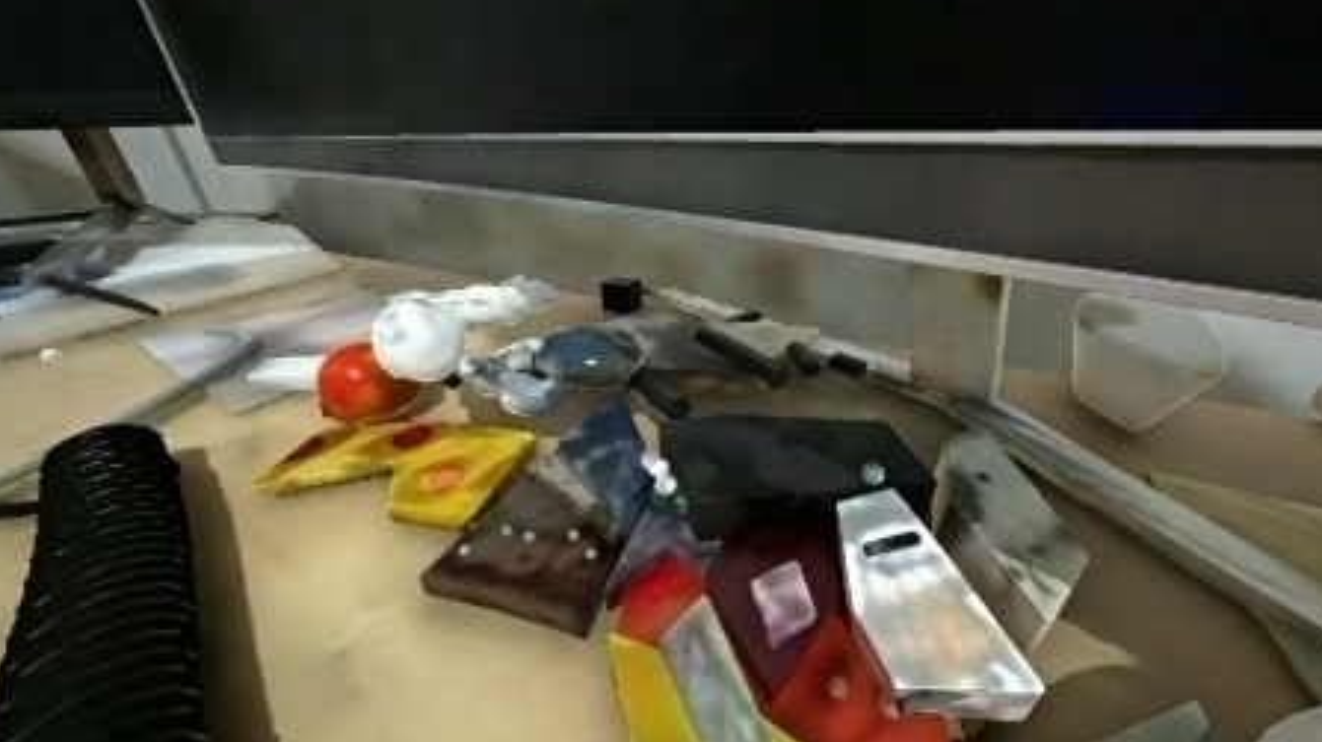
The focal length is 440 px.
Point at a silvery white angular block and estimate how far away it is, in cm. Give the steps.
Location: (947, 640)
Endpoints: (866, 659), (966, 584)
Size in pixels = √((966 − 866)² + (659 − 584)²) = 125 px
Real size ≈ 2.6 cm
Depth = focal length × real size ÷ size in pixels = 440 × 2.6 ÷ 125 = 9.2 cm
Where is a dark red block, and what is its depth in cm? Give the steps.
Location: (782, 572)
Endpoints: (766, 529), (780, 697)
Size in pixels = √((780 − 766)² + (697 − 529)²) = 169 px
Real size ≈ 3.7 cm
Depth = focal length × real size ÷ size in pixels = 440 × 3.7 ÷ 169 = 9.6 cm
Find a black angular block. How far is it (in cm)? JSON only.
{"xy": [758, 459], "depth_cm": 12.8}
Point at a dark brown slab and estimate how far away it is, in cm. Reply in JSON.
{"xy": [551, 545], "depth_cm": 12.3}
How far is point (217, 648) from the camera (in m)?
0.106
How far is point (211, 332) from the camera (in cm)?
25.9
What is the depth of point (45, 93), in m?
0.257
